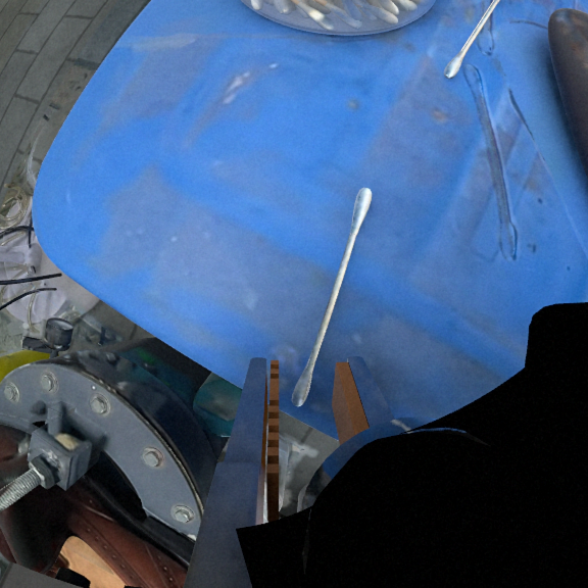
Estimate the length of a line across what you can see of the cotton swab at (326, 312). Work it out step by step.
True size: about 6.9 cm
Edges: (296, 406), (367, 187)
Size in the image = sqrt((367 - 296)^2 + (406 - 187)^2) = 230 px
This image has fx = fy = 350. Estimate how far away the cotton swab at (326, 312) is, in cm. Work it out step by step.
Depth = focal length * true size / size in the image = 350 * 6.9 / 230 = 10.5 cm
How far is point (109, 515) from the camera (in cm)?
21.3
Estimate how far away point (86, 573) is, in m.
0.222
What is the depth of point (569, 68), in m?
0.073
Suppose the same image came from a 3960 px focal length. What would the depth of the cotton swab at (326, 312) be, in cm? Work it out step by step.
Depth = focal length * true size / size in the image = 3960 * 6.9 / 230 = 118.8 cm
